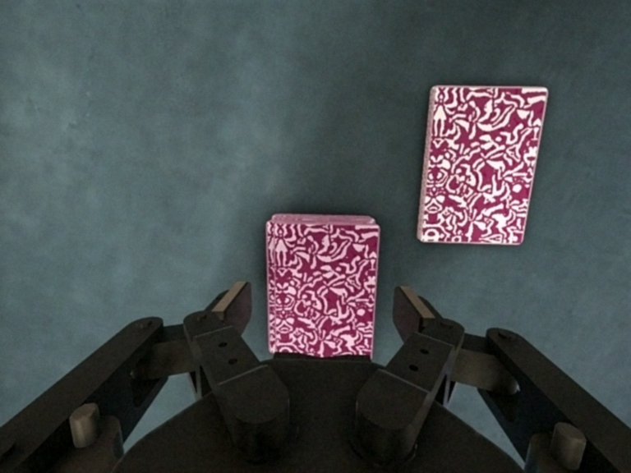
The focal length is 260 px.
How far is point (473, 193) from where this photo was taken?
0.16 m

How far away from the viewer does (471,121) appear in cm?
15.1

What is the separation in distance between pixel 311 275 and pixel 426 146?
0.10 m

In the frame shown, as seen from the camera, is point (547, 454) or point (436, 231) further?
point (436, 231)

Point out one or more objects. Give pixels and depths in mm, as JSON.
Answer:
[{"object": "pink patterned block", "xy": [481, 149], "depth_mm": 153}]

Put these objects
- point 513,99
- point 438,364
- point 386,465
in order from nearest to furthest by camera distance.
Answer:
1. point 386,465
2. point 438,364
3. point 513,99

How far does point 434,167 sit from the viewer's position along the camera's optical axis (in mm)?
156

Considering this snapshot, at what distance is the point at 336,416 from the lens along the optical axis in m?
0.06

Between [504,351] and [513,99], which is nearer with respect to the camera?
[504,351]

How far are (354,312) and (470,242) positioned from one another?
3.31 inches

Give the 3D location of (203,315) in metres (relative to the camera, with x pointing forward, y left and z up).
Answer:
(0.101, 0.043, -0.031)

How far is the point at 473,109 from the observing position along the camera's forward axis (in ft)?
0.49

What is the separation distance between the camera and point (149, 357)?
0.09 metres

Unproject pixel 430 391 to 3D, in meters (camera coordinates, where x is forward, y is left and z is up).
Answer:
(0.062, -0.027, -0.036)

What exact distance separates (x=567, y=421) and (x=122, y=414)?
11.7cm

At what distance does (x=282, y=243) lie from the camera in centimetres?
15.8

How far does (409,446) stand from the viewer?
0.05 metres

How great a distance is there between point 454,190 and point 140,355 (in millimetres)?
172
